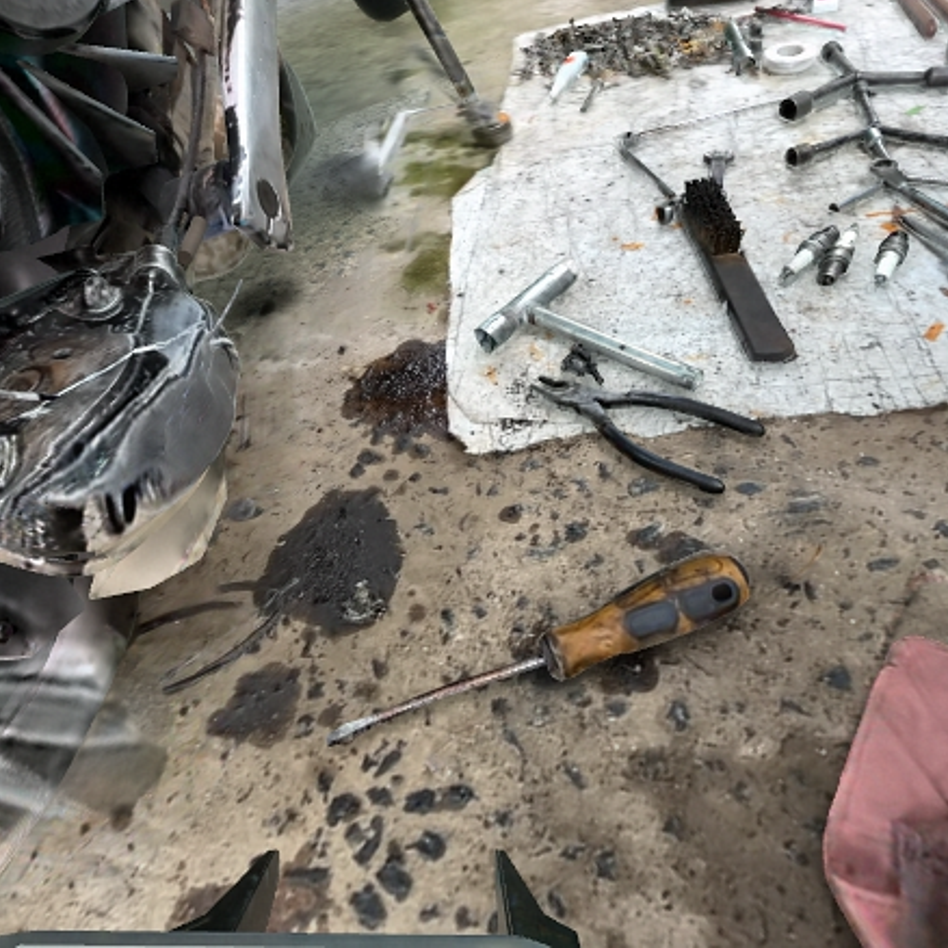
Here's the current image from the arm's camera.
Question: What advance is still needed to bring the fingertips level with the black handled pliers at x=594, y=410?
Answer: 369 mm

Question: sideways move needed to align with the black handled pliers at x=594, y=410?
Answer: Right: 116 mm

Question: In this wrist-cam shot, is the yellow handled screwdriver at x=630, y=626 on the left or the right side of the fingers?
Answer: Right

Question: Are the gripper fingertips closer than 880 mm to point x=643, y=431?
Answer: Yes

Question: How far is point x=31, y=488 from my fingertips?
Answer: 122 mm

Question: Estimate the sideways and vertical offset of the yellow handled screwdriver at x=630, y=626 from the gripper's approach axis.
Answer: Right: 108 mm, down: 26 mm

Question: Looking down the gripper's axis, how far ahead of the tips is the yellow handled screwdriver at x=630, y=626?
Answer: 223 mm

